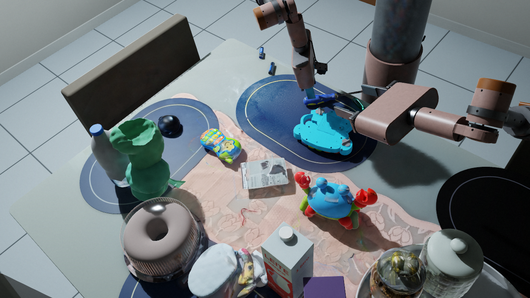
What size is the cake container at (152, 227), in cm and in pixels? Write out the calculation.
Actual size ≈ 16.9 cm
Opposite edges: (127, 257), (192, 214)
Size in pixels = √((192 - 127)² + (257 - 214)²) = 78 px
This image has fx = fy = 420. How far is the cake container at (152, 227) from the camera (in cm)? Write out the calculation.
Depth = focal length · actual size / size in pixels = 420 · 16.9 / 78 = 91.0 cm
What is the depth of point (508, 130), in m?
0.728
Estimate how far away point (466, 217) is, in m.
1.001
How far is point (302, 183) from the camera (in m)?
0.977
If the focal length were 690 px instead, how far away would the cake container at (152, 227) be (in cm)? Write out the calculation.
Depth = focal length · actual size / size in pixels = 690 · 16.9 / 78 = 149.5 cm
